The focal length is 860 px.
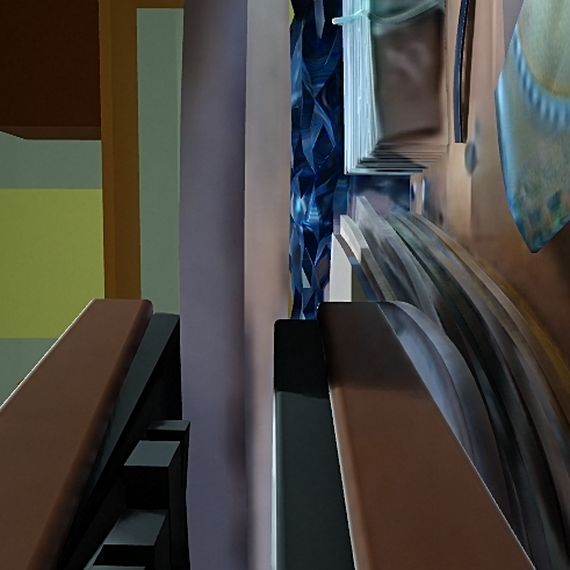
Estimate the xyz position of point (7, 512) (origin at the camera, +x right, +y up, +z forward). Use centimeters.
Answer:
(-1.1, -0.9, 3.4)

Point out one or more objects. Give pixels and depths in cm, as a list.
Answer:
- black strap (459, 103): 35.0 cm

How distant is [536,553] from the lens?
18.4cm

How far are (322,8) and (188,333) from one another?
459 mm

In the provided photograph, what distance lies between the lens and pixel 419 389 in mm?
46

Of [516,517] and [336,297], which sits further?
[336,297]

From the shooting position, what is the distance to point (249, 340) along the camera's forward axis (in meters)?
0.054

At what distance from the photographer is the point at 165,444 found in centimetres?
4.2

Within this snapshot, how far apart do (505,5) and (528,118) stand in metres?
0.049

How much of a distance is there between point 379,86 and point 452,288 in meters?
0.132

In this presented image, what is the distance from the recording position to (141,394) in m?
0.047

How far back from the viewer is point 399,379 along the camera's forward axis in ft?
0.156

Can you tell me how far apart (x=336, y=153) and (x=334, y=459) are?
455 mm

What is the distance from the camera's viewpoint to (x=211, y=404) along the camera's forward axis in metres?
0.050

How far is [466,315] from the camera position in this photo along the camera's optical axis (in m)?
0.268

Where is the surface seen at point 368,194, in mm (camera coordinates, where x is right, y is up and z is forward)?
(47, 51, 484)

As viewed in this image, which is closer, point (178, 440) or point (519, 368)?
point (178, 440)

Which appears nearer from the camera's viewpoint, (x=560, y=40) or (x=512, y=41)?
(x=560, y=40)
